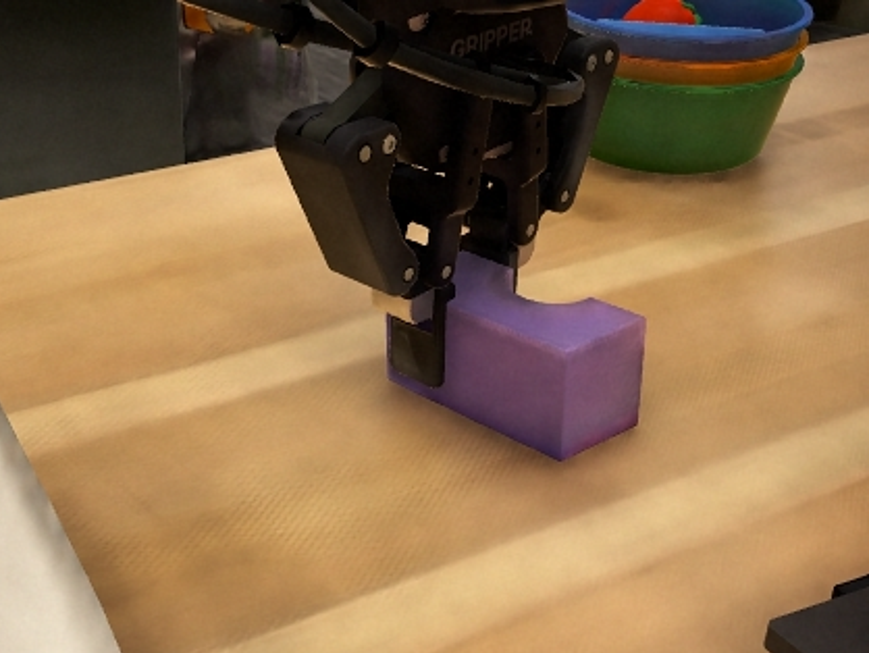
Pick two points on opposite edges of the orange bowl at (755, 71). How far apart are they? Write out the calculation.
Real size ~ 8.1 cm
Opposite edges: (619, 77), (800, 53)
Size in the image = sqrt((800 - 619)**2 + (77 - 53)**2) = 183 px
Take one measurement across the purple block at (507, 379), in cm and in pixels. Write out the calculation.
Real size ~ 4.3 cm
Opposite edges: (490, 428), (536, 301)
Size in the image = sqrt((536 - 490)**2 + (428 - 301)**2) = 135 px
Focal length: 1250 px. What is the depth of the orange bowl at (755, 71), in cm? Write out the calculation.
Depth = focal length * real size / size in the image = 1250 * 8.1 / 183 = 55.3 cm
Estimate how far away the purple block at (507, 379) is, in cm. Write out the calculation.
Depth = focal length * real size / size in the image = 1250 * 4.3 / 135 = 39.8 cm
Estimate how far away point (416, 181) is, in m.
0.374
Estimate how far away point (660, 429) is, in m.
0.401
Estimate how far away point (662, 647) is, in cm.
31.5
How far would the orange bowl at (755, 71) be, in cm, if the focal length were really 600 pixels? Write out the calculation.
Depth = focal length * real size / size in the image = 600 * 8.1 / 183 = 26.6 cm
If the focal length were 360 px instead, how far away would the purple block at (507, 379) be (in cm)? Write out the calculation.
Depth = focal length * real size / size in the image = 360 * 4.3 / 135 = 11.5 cm
